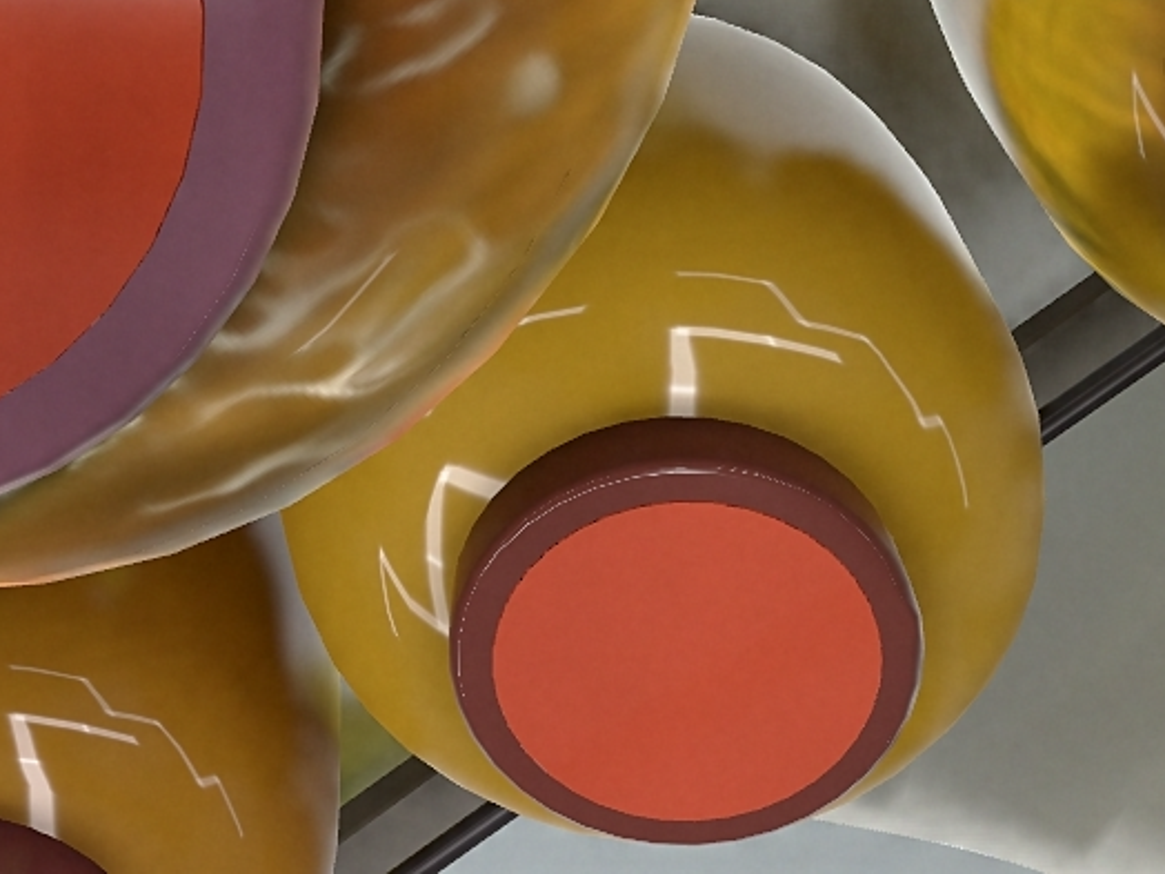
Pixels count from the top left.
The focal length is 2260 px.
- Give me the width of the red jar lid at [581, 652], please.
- 6.9 centimeters
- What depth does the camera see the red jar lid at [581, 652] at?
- 33.3 centimeters
